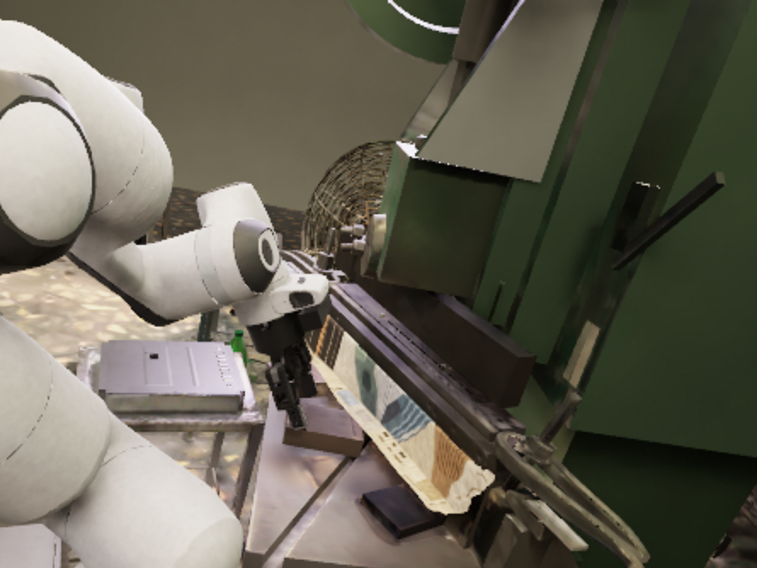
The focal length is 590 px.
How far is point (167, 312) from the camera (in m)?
0.687
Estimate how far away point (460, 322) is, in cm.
77.1
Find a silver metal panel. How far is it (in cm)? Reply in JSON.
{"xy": [182, 363], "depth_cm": 135.0}
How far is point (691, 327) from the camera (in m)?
0.665
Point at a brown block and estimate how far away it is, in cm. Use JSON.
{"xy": [327, 427], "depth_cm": 87.9}
